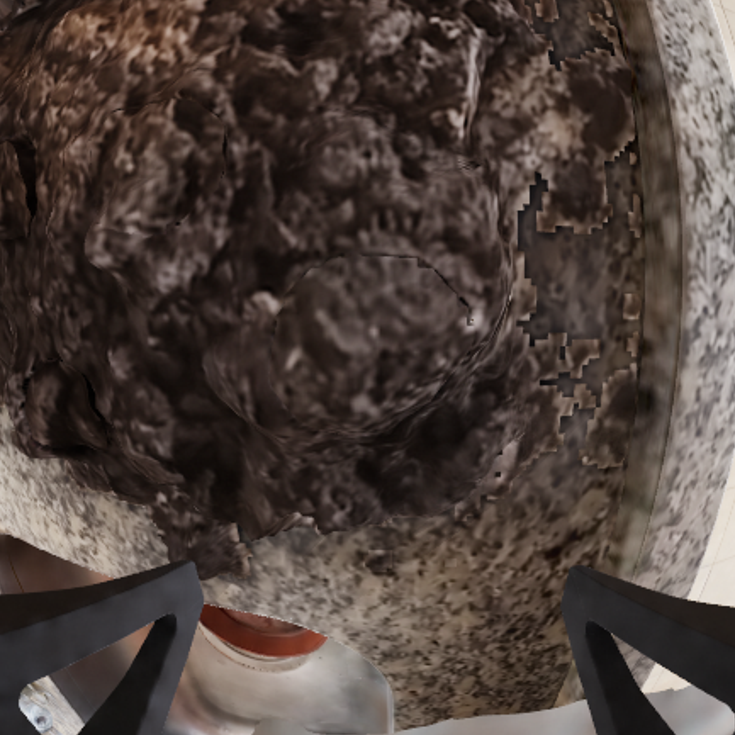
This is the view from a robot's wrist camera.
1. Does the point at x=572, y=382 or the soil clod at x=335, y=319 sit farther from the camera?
The more distant is the point at x=572, y=382.
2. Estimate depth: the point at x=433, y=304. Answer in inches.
Approximately 3.5 in.
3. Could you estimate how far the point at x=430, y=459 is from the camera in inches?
Roughly 5.0 in from the viewpoint.
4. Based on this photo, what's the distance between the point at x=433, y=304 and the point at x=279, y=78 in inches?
2.8 in or so.
